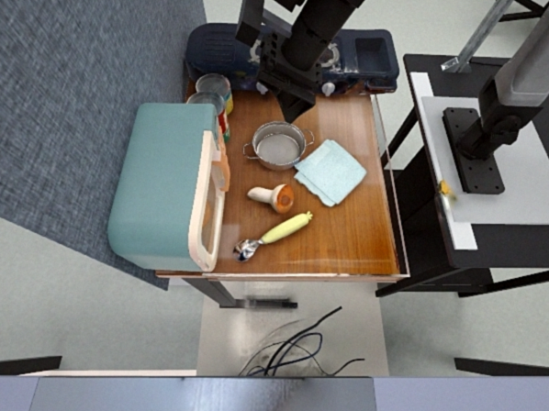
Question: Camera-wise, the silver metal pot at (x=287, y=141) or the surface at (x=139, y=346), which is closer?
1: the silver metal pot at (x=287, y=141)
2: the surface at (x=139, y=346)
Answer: 1

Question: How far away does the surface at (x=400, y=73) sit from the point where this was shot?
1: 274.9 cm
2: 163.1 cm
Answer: 2

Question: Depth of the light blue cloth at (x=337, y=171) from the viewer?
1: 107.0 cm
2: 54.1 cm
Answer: 2

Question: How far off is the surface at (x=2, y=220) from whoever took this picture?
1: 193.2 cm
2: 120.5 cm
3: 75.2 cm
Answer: 2

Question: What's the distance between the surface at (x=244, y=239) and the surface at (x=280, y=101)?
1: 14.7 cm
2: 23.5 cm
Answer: 2

